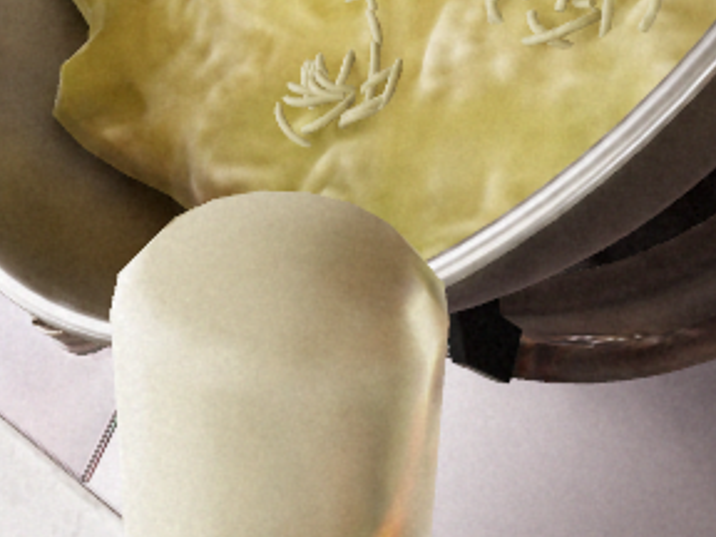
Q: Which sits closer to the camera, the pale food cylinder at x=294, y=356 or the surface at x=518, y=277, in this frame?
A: The pale food cylinder at x=294, y=356.
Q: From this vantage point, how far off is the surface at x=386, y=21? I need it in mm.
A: 399 mm.
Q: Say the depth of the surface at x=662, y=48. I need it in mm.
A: 353 mm.
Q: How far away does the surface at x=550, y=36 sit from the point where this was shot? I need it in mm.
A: 364 mm.
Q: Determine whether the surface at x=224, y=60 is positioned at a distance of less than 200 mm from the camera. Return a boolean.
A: False
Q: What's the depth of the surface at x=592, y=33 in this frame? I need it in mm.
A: 364 mm.
